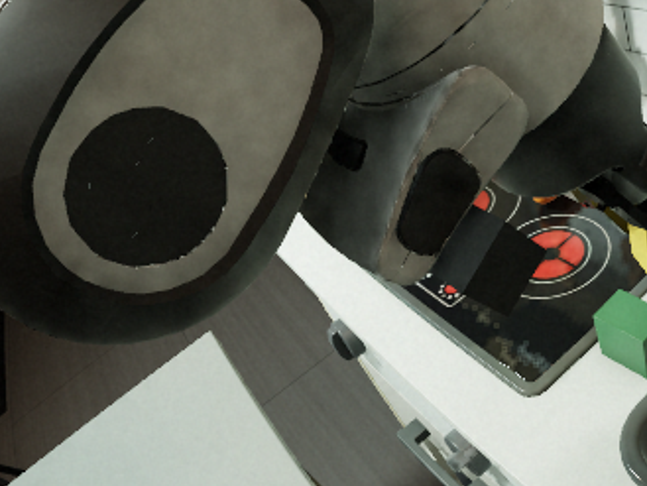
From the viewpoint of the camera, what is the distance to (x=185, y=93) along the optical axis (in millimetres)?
111

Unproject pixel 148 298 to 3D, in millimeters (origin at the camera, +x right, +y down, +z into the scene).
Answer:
(-37, 12, 127)

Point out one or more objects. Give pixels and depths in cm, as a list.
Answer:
- green block (620, 317): 32.5 cm

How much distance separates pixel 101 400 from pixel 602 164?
1534 mm

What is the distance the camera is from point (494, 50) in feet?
0.507

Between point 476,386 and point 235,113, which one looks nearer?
point 235,113

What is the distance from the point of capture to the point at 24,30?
0.102 m

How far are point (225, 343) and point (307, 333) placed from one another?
228 millimetres

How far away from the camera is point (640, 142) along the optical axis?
0.204m

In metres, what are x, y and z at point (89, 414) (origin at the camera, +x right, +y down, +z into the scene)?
(-0.613, 0.430, 1.487)

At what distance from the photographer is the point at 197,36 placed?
108 millimetres

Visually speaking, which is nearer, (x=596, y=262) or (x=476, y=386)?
(x=476, y=386)

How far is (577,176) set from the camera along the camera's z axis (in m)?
0.205

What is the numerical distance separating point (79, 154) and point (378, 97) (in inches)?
3.71

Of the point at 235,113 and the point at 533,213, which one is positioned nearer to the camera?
the point at 235,113

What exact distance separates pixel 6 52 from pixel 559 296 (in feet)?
1.247

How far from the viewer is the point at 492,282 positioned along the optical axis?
0.182 m

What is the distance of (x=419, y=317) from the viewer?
0.455 metres
